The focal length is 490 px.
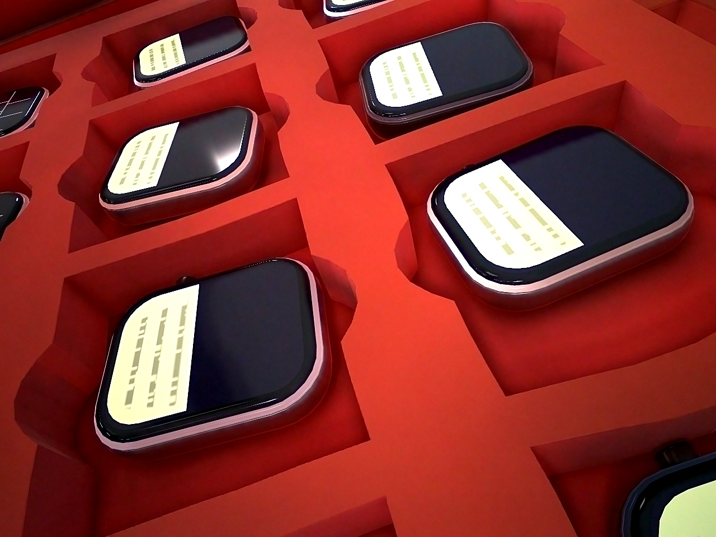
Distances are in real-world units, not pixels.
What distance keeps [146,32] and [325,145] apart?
137mm

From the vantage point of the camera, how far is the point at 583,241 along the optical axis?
0.321 ft

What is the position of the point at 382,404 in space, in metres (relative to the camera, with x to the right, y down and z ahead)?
(0.004, 0.023, 0.081)

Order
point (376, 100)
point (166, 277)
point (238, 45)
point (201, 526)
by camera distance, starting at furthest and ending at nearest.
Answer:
point (238, 45)
point (376, 100)
point (166, 277)
point (201, 526)

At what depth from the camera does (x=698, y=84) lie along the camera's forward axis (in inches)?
4.34

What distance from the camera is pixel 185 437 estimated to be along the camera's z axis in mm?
94

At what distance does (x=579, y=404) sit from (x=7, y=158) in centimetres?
18.9

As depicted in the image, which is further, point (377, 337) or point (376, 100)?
point (376, 100)

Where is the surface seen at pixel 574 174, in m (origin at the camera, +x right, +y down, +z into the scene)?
(0.049, -0.021, 0.110)

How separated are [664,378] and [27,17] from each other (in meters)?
0.315

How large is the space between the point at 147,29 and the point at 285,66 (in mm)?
93

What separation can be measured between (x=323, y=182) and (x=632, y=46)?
0.086 metres

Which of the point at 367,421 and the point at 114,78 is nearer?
the point at 367,421

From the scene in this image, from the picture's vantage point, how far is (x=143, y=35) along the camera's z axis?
8.34 inches

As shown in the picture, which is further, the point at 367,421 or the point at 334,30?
the point at 334,30

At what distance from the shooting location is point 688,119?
4.11 inches

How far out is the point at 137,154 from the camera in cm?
15.6

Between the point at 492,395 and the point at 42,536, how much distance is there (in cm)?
8.1

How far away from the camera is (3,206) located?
0.504 ft

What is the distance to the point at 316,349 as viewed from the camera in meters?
0.098

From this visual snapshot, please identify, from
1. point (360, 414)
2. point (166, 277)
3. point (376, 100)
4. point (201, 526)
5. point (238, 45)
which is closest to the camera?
point (201, 526)

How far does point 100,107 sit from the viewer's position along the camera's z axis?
0.168 m

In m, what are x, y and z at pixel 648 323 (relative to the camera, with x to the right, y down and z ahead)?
(0.058, 0.011, 0.098)
